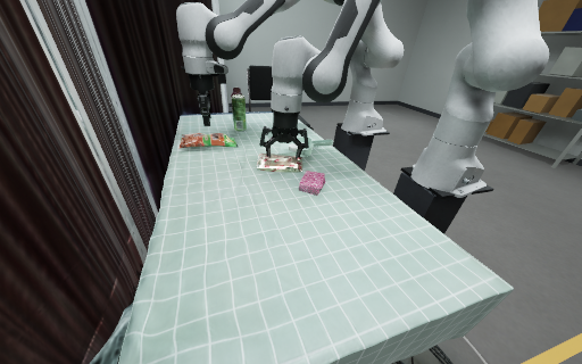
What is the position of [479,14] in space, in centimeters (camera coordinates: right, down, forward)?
(40.0, -35.6, 46.1)

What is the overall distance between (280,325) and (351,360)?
0.107 m

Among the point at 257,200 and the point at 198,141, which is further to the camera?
the point at 198,141

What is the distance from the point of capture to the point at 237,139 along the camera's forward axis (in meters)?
0.900

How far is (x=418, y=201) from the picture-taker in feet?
2.230

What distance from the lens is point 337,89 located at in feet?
1.608

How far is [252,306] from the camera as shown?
1.092 feet

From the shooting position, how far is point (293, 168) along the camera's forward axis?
0.686 metres

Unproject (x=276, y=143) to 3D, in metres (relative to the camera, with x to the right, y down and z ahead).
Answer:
(-0.058, -0.155, 0.883)

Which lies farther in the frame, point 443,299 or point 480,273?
point 480,273

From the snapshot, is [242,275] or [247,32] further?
[247,32]

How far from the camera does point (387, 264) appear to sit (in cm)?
41.3

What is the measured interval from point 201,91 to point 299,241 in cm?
57.6

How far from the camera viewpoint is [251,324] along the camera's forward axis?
30.9 centimetres

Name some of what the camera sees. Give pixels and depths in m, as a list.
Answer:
- shiny brownish bag [262, 164]: 0.684 m
- green drink can [239, 114]: 0.935 m

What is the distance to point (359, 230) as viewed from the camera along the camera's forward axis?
1.598 feet

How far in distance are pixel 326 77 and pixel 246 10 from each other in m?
0.311

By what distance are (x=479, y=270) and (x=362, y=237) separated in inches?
8.49
